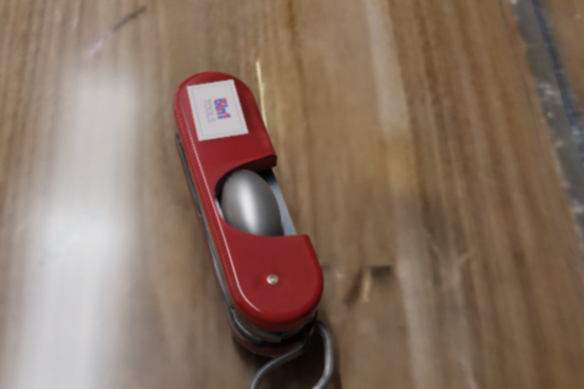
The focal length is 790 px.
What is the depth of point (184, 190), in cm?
31.4
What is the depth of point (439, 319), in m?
0.300
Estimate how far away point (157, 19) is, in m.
0.360
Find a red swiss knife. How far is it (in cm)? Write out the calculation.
Position in the image: (267, 287)
Opposite edges: (207, 254), (294, 229)
Size in pixels = √((294 − 207)² + (254 − 229)²) = 91 px
True size ≈ 3.2 cm
Depth = focal length × true size / size in pixels = 790 × 3.2 / 91 = 27.8 cm
